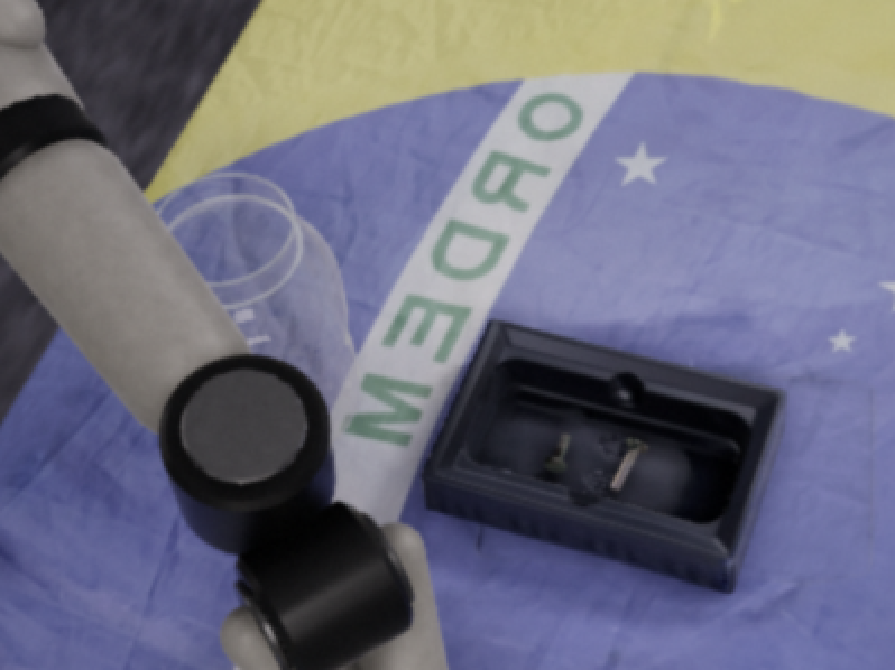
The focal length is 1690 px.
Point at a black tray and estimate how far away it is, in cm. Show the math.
Position in the image: (492, 471)
Edges: (451, 405), (764, 494)
Size in the image = √((764 − 451)² + (494 − 405)²) = 325 px
Actual size ≈ 17.6 cm
Distance = focal length × actual size ÷ size in the image = 1690 × 17.6 ÷ 325 = 91.5 cm
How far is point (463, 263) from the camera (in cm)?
102.9
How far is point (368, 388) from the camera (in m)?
0.98
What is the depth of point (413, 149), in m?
1.09
